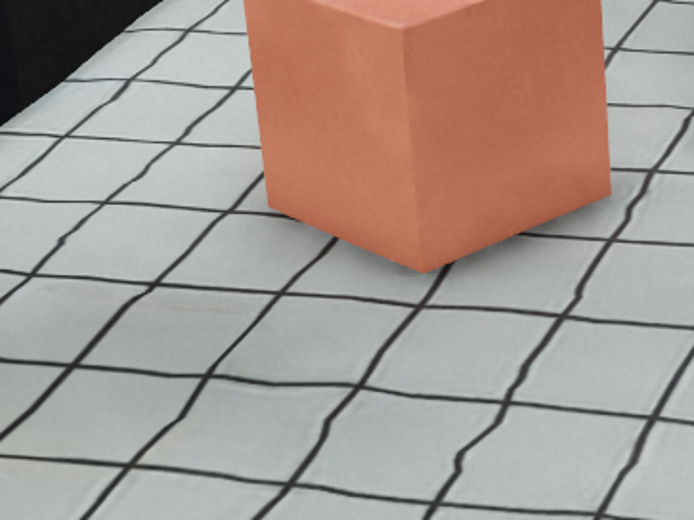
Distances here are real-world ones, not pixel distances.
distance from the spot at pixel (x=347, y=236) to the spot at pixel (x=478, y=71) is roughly 6.3 centimetres
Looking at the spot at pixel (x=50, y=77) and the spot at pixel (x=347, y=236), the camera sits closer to the spot at pixel (x=347, y=236).
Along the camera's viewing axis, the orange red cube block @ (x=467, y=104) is 67.1 centimetres out.
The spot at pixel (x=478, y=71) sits 67.0 centimetres from the camera.
